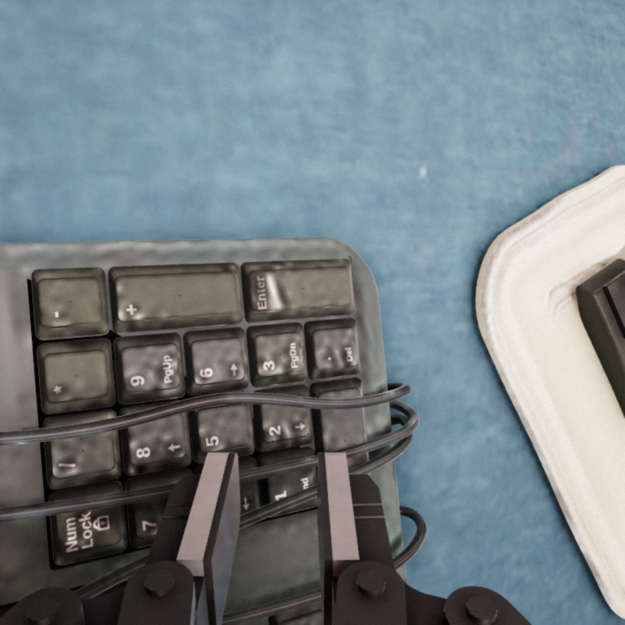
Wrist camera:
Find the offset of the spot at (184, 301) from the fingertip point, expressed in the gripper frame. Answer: left: 2.7 cm, up: 3.3 cm, forward: 4.4 cm
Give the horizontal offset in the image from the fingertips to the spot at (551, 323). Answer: right: 10.6 cm
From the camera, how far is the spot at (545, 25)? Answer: 28.0 cm
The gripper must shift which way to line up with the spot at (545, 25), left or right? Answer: right
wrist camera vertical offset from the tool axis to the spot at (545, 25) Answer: up: 10.6 cm
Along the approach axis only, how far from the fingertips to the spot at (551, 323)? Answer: 11.9 cm
